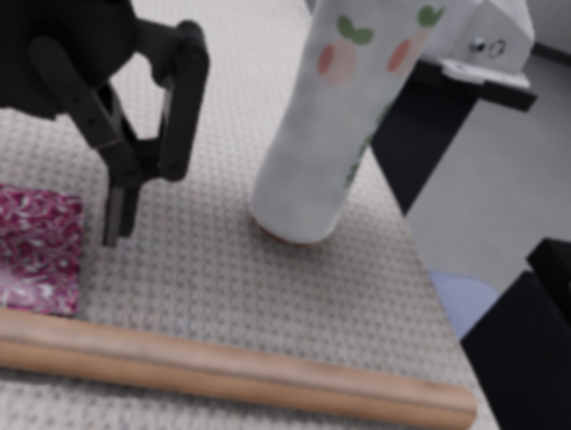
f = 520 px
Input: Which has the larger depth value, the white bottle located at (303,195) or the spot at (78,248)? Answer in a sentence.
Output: Of the white bottle located at (303,195) and the spot at (78,248), the one sitting further away is the white bottle located at (303,195).
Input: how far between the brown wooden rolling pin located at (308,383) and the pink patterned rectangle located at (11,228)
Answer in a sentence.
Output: A straight line from the brown wooden rolling pin located at (308,383) to the pink patterned rectangle located at (11,228) would be 171 mm long.
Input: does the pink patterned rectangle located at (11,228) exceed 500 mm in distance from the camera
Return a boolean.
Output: false
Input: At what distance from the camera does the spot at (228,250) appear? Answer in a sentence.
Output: The camera depth at the spot at (228,250) is 321 mm.
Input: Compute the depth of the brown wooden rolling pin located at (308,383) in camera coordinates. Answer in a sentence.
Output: From where the picture was taken, the brown wooden rolling pin located at (308,383) is about 229 mm away.
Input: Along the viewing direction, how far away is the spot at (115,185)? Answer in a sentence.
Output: The spot at (115,185) sits 233 mm from the camera.
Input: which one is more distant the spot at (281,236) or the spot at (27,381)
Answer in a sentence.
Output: When the spot at (281,236) and the spot at (27,381) are compared by camera distance, the farther is the spot at (281,236).
